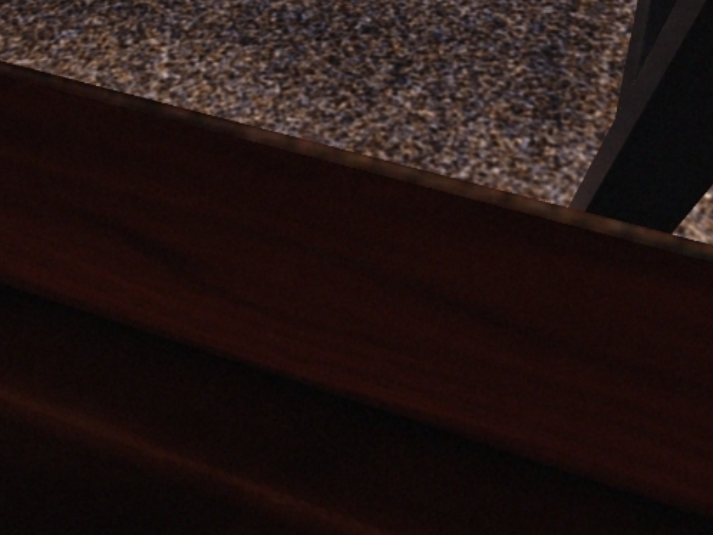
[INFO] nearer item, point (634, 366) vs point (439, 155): Point (634, 366)
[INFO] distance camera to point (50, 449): 18.3 centimeters
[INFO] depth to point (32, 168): 12.5 centimeters
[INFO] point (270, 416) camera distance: 18.8 centimeters
